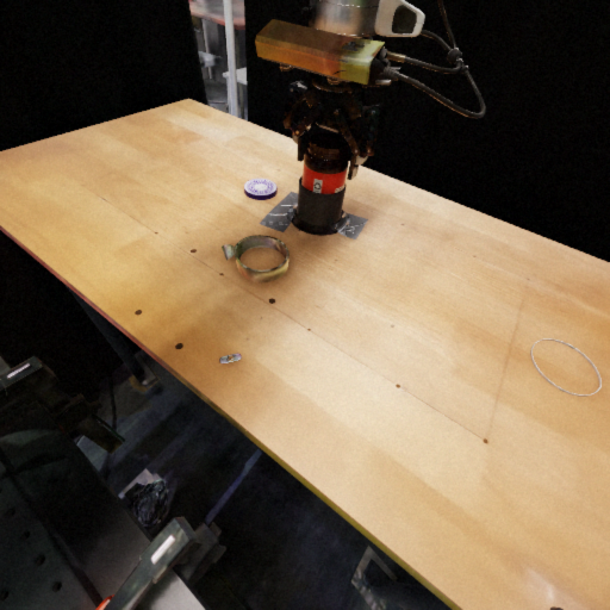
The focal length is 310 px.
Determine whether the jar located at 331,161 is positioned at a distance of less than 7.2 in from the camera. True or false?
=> false
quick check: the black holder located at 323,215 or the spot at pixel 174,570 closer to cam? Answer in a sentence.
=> The spot at pixel 174,570 is nearer.
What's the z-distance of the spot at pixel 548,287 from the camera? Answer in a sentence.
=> Its depth is about 19.2 in.
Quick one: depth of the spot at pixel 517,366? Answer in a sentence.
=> Its depth is about 15.3 in.
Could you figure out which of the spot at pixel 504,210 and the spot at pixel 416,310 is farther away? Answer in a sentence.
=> The spot at pixel 504,210 is further.
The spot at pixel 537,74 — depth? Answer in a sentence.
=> It's 25.3 in away.
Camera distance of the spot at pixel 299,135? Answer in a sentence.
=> That's 18.5 in.
